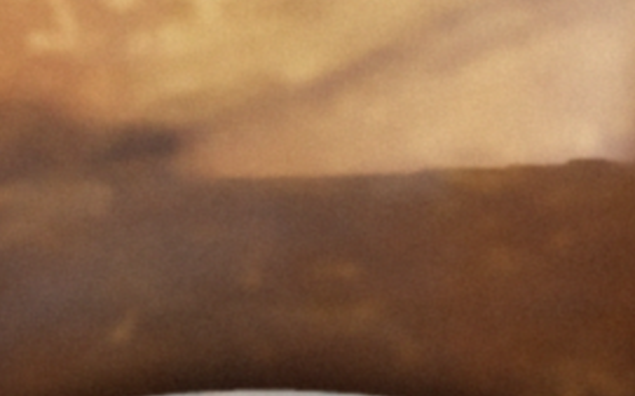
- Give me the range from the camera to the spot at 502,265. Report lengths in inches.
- 3.7 inches
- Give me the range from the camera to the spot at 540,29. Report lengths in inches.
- 3.5 inches
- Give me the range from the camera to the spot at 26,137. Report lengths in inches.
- 3.3 inches
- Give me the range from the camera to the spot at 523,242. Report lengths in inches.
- 3.7 inches
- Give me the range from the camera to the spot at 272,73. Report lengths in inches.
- 3.4 inches
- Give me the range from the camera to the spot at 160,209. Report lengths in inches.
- 3.5 inches
